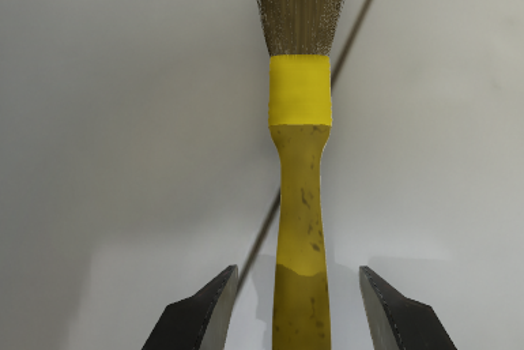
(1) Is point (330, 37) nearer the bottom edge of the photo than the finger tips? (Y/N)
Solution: N
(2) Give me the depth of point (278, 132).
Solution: 14.4cm
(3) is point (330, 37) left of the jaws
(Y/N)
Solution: N
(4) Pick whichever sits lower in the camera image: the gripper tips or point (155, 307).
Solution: Point (155, 307)
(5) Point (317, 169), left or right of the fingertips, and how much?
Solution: 0.8cm right
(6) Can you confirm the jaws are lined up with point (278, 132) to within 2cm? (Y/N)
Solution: N
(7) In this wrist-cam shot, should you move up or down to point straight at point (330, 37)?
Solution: Up
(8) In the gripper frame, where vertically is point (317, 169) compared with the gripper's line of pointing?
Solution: 3.3cm up
